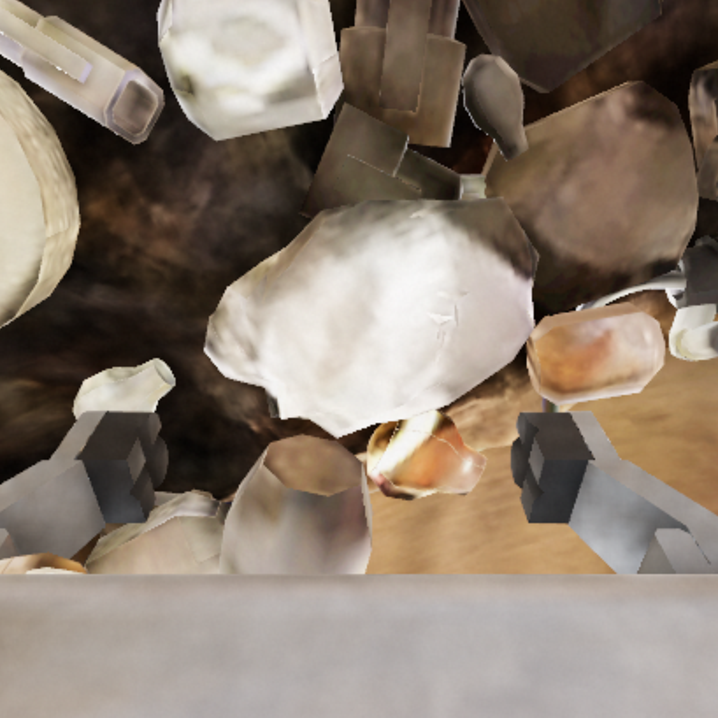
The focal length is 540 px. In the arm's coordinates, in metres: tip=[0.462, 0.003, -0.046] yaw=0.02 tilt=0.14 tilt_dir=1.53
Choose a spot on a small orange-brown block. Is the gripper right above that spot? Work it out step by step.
Small orange-brown block: at (566, 357)
Going straight down, the gripper lands at: (340, 398)
Error right in the image ≈ 0.078 m
Error up in the image ≈ -0.014 m (measured in the arm's xy plane; from this camera angle, the point appears above the landing spot)
Image right, in the arm's axes = (cos(yaw), sin(yaw)) = (cos(0.02), sin(0.02)) = (1.000, 0.020)
Image up, in the arm's axes = (-sin(yaw), cos(yaw)) = (-0.020, 1.000)
Move = error right × image right + error up × image up = 0.078 × (1.000, 0.020) + (-0.014) × (-0.020, 1.000) = (0.078, -0.012) m
New position = tip + move = (0.462, 0.003) + (0.078, -0.012) = (0.540, -0.009) m
Distance to move = √(0.078² + (-0.012)²) = 0.079 m
Lined up (within 0.02 m)? 0.079 ≥ 0.02, so no
